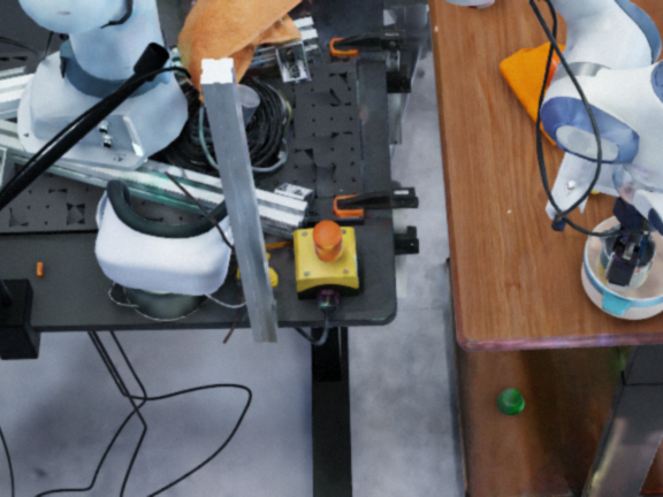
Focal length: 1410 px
**Can you tell how far point (500, 38) is from the camera? In m, please. Round it. Format: JSON**
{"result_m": 2.0}

**Camera distance of the yellow emergency stop box at (328, 268)? In m, please. Round it. Format: JSON**
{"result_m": 1.7}

**am i right that the headset at (152, 267) is further from camera than point (649, 119)
Format: JSON**
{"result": true}

**Compare point (648, 73) with point (365, 160): which one is closer to the camera? Format: JSON**
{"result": "point (648, 73)"}

**Can you measure the black clamp at (385, 43) to the headset at (152, 267)? In m, please. Round it. Format: JSON**
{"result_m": 0.5}

**Where along the depth axis is the black clamp at (385, 43), counting from the camera? In m, please. Round it. Format: JSON**
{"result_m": 1.9}

**Tell me the distance from the viewpoint to point (153, 478). In m, please. Round it. Format: JSON**
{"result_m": 2.4}

